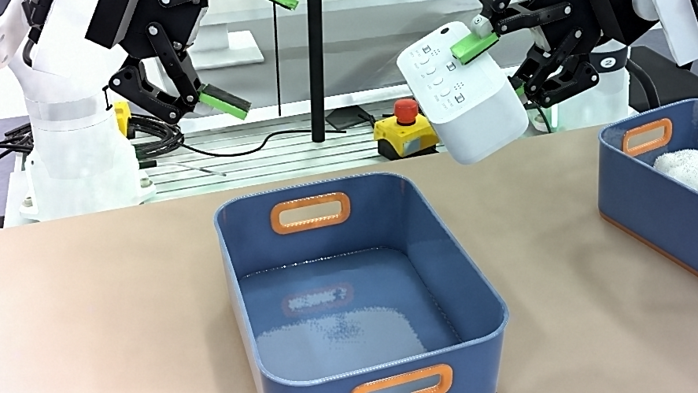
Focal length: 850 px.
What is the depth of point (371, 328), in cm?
77.8
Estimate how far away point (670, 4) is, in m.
0.61
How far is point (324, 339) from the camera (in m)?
0.77
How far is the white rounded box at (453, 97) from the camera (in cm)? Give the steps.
Real size: about 6.8 cm
Edge pixels: (424, 115), (501, 69)
Size in pixels = sqrt((501 - 424)^2 + (115 - 69)^2) = 90 px
Distance from the camera = focal length * real size / size in pixels = 850 * 6.8 / 90 = 64.2 cm
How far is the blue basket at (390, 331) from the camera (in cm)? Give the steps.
Real size: about 21.8 cm
Edge pixels: (226, 282), (489, 282)
Size in pixels = 489 - 226 = 263 px
Distance from the camera = focal length * real size / size in pixels = 850 * 21.8 / 263 = 70.5 cm
